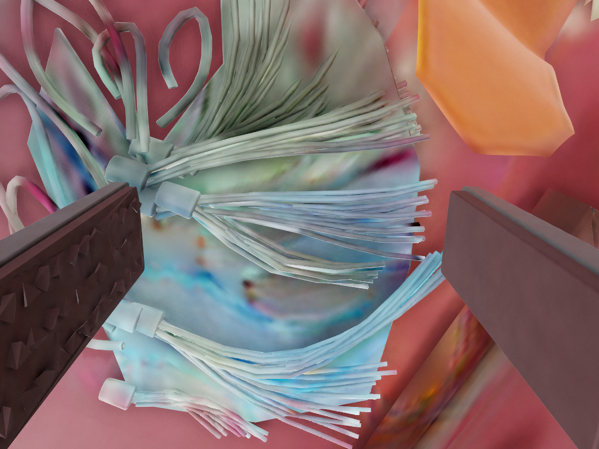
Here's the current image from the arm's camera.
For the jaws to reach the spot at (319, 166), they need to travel 0.7 centimeters right, 0.8 centimeters up and 3.2 centimeters forward.
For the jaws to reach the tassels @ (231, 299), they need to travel 2.0 centimeters left, 3.3 centimeters down and 3.1 centimeters forward.
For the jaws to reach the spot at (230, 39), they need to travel 1.7 centimeters left, 4.2 centimeters up and 3.1 centimeters forward.
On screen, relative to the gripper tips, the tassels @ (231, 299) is lower.
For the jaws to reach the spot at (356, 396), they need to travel 2.0 centimeters right, 6.8 centimeters down and 2.9 centimeters forward.
